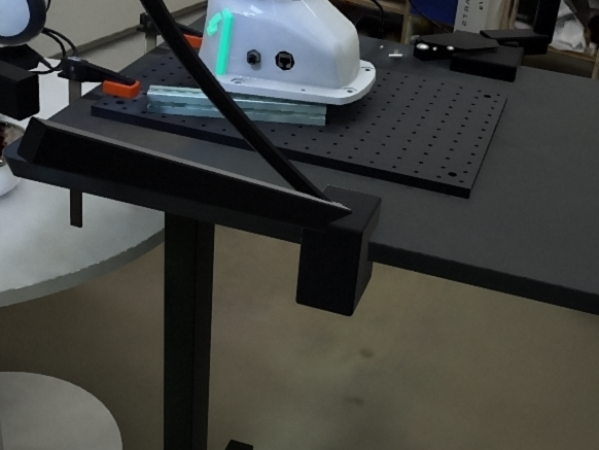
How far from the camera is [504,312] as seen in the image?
8.440 ft

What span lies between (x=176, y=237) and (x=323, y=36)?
39.1cm

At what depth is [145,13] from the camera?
4.331 ft

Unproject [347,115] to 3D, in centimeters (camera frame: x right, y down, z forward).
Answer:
(5.9, -13.4, 114.3)

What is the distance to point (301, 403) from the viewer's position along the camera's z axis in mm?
2187

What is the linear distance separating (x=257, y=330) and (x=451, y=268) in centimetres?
155.9

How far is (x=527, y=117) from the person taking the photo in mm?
1216

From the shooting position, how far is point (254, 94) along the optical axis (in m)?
1.090

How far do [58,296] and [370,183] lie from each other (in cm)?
165.2

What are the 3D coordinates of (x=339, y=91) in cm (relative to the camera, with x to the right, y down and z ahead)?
(4.7, -15.8, 109.7)

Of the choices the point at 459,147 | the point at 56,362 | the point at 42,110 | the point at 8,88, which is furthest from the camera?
the point at 56,362

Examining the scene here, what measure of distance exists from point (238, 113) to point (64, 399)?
1.480 m

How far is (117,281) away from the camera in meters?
2.567

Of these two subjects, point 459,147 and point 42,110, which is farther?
point 42,110

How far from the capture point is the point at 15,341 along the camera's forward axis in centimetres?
231.1

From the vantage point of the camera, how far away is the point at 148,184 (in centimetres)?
70.0

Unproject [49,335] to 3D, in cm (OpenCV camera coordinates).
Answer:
(-62.2, 27.5, 234.2)

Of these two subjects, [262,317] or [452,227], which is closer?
[452,227]

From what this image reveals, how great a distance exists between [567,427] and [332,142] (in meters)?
1.377

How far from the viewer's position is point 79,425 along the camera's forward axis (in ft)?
6.702

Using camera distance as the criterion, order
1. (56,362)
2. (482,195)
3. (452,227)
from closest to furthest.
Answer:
1. (452,227)
2. (482,195)
3. (56,362)

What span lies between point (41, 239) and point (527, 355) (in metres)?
1.455

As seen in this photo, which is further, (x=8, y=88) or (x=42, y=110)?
(x=42, y=110)
